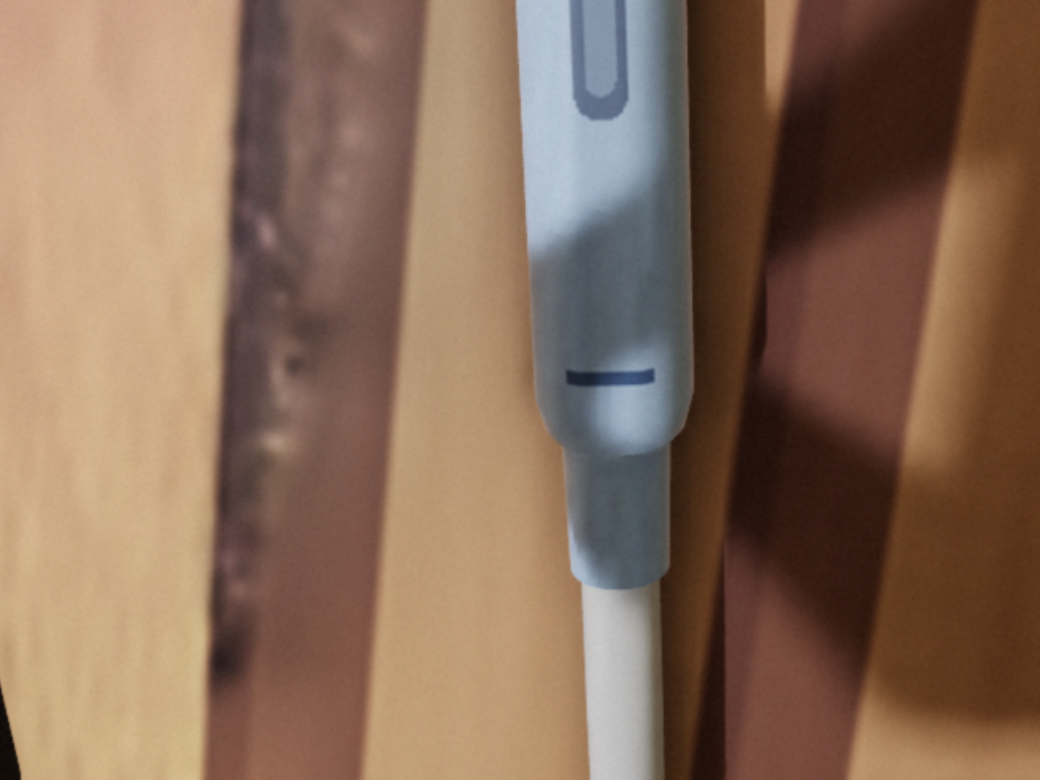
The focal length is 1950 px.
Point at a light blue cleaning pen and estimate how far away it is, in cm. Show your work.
Position in the image: (628, 391)
Edges: (522, 121), (688, 117)
Apparent span = √((688 − 522)² + (121 − 117)²) = 166 px
Real span ≈ 1.2 cm
Depth = focal length × real span / apparent span = 1950 × 1.2 / 166 = 14.1 cm
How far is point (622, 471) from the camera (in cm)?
14.7
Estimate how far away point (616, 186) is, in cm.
13.8
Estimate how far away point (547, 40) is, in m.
0.14
